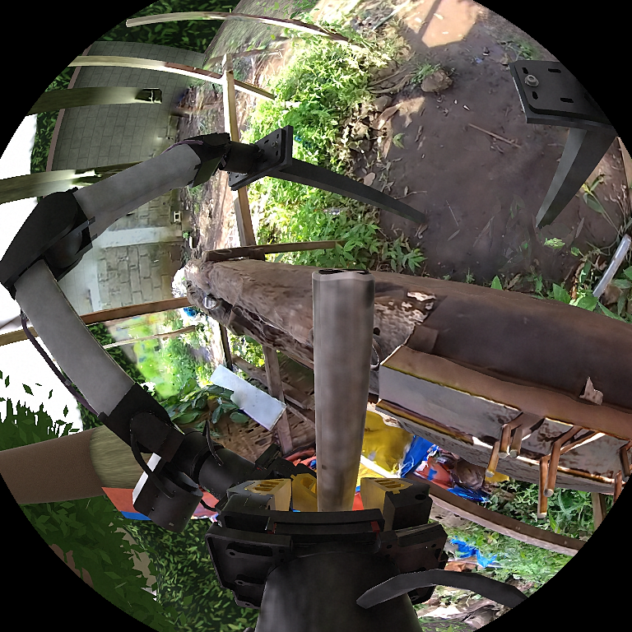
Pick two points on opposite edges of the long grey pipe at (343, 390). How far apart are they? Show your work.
Actual size: about 2.6 cm
Opposite edges: (314, 390), (368, 390)
Size in the image = 368 - 314 = 54 px
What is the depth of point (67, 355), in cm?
14.7
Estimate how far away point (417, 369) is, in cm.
22.4
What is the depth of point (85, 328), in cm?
16.9
